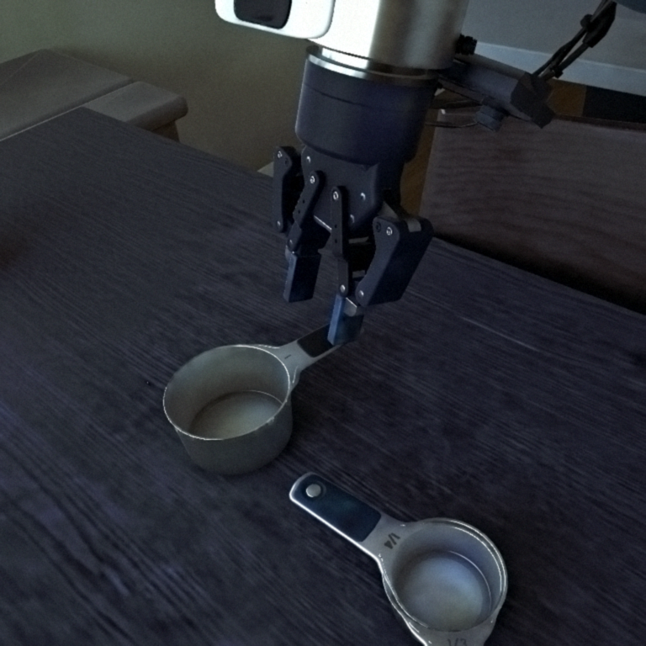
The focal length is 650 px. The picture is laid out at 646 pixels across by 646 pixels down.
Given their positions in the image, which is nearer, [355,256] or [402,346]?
[355,256]

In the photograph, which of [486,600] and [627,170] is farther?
[627,170]

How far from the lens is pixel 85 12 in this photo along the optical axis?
150.2cm

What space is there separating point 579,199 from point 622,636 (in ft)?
1.208

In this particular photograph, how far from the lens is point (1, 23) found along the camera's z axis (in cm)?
137.8

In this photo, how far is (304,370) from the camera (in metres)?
0.513

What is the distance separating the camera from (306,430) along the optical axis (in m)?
0.468

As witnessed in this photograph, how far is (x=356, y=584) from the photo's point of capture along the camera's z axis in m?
0.378

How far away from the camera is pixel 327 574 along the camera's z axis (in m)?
0.384

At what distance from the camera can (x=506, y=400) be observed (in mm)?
470

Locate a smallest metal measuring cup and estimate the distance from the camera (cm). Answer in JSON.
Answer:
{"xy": [446, 561], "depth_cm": 37.8}

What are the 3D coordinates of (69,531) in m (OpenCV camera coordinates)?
(-0.165, 0.135, 0.424)

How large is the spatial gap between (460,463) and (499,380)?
8.2 cm

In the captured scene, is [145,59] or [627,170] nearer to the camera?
[627,170]

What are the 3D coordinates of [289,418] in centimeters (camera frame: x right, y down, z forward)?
(-2.3, 6.6, 45.0)

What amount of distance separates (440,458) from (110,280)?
0.368 m

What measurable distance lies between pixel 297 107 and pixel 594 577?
1985 mm

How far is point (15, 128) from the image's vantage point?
1.126 m
